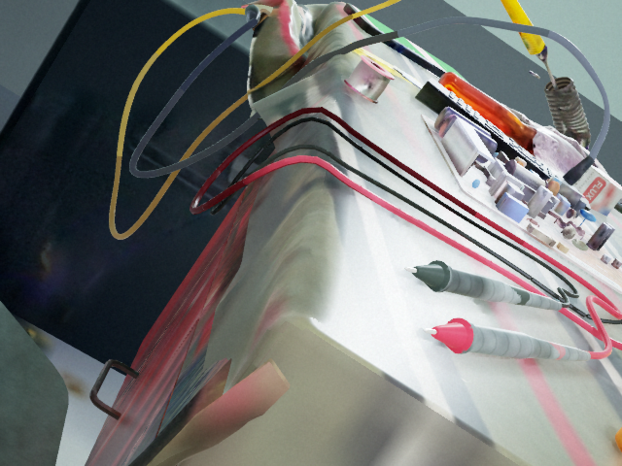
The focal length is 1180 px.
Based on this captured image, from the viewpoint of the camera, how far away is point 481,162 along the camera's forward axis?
87.8 cm

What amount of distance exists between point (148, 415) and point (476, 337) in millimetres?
185

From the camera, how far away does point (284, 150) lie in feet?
1.94

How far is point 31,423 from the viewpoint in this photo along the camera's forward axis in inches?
36.27

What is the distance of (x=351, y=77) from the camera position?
83.7 cm

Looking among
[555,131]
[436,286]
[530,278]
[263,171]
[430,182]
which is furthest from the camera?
[555,131]

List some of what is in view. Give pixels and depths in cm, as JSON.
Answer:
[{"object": "yellow cord", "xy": [155, 202], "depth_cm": 111.5}, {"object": "red probe cable", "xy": [599, 355], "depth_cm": 54.5}, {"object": "circuit board", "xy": [476, 168], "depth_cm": 85.0}, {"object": "grey power cord", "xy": [577, 174], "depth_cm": 92.7}, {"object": "solder spool", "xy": [366, 75], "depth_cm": 82.8}, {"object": "black probe cable", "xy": [565, 300], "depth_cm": 61.6}]

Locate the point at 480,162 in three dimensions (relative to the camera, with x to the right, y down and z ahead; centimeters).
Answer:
(12.6, -5.2, 87.9)

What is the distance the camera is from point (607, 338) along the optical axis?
58.1cm

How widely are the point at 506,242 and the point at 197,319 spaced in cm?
18.9

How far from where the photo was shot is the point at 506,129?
1.11m

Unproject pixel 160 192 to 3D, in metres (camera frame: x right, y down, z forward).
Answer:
(-0.142, -0.038, 1.115)

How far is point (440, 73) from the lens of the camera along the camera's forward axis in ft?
4.08

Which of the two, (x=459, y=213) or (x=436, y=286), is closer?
(x=436, y=286)

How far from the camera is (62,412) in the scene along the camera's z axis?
963 mm

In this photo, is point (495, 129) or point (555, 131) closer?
point (495, 129)

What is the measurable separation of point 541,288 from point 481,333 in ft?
0.64

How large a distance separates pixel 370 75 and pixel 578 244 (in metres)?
0.18
